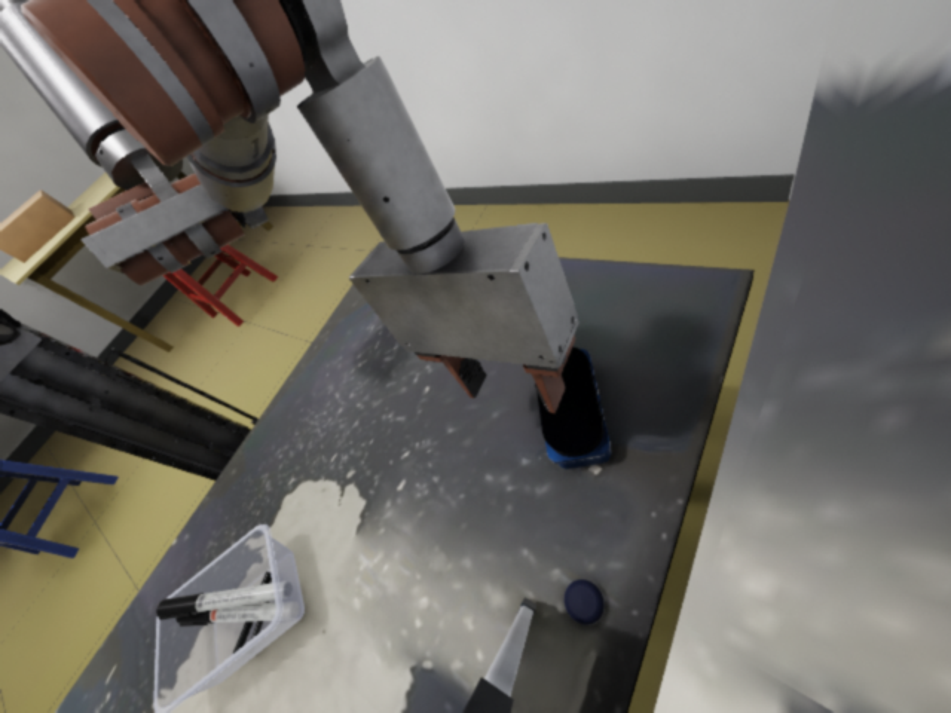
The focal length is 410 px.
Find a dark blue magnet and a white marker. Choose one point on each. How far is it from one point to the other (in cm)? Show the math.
Dark blue magnet: at (581, 591), depth ~ 34.7 cm
White marker: at (216, 617), depth ~ 45.7 cm
Offset in the image plane ~ 39.3 cm
Depth offset = 45.7 - 34.7 = 11.0 cm
Straight-line distance = sqrt(offset in the image plane**2 + depth offset**2) = sqrt(39.3**2 + 11.0**2) = 40.8 cm
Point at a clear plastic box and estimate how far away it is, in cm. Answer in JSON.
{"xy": [192, 649], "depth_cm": 46.2}
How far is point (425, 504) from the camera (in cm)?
46.4
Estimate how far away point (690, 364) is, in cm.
42.2
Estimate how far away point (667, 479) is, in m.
0.376
